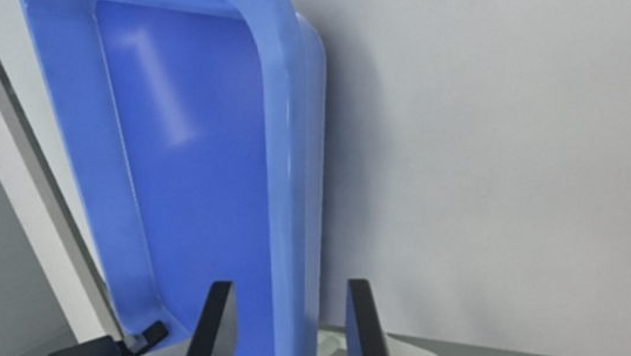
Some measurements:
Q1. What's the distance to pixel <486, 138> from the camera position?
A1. About 14.5 centimeters

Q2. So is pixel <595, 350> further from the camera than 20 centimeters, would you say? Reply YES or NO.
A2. NO

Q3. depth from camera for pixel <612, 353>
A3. About 13.7 centimeters

